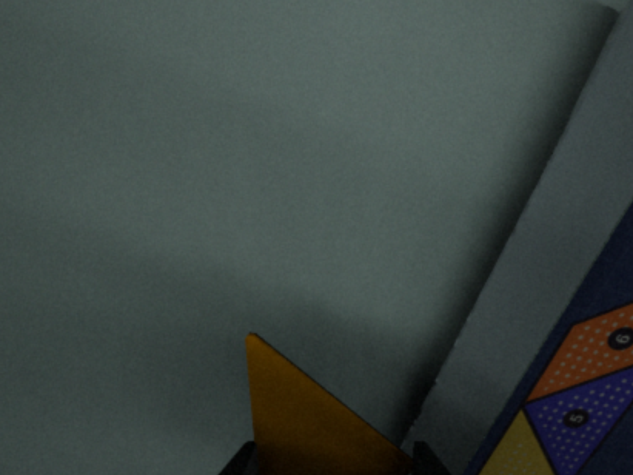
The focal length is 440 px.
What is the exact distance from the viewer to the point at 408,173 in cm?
13.4

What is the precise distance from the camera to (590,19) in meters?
0.116

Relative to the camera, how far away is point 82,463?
185 mm

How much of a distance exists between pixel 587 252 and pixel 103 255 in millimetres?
144

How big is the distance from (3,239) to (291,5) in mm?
117

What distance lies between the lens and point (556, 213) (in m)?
0.115

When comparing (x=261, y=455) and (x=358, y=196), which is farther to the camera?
(x=358, y=196)

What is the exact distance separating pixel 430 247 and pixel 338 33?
2.72 inches

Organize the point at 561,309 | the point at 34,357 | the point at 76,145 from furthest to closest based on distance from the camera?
the point at 34,357 → the point at 76,145 → the point at 561,309

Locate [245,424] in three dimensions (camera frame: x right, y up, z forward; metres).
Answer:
(-0.027, -0.073, 0.173)

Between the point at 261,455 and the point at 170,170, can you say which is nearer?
the point at 261,455

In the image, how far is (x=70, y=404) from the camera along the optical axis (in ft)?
0.571

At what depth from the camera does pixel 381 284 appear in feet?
0.485

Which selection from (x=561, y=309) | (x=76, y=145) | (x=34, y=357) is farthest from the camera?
(x=34, y=357)

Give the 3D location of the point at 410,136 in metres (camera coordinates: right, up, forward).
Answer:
(0.028, 0.030, 0.130)

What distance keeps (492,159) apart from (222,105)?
8.1 cm

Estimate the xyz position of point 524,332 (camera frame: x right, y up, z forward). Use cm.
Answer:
(5.9, -2.7, 12.2)

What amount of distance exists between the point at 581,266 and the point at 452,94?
0.190 ft

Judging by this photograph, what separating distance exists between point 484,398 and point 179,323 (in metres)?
0.104

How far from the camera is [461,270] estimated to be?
0.473 ft

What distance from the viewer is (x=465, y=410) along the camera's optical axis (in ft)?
0.452

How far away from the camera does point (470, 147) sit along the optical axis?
13.0 cm

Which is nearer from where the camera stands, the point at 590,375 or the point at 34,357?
the point at 590,375
